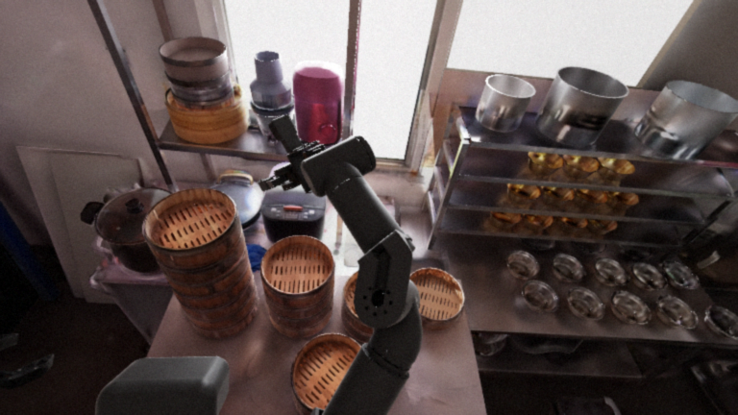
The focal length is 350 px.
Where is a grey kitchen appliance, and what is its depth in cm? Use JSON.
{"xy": [264, 98], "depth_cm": 115.0}
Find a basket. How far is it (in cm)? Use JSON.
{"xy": [218, 251], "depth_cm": 82.0}
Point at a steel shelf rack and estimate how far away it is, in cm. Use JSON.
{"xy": [473, 162], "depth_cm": 142.9}
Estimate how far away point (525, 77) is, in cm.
136.5
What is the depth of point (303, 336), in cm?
109.5
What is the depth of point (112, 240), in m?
1.16
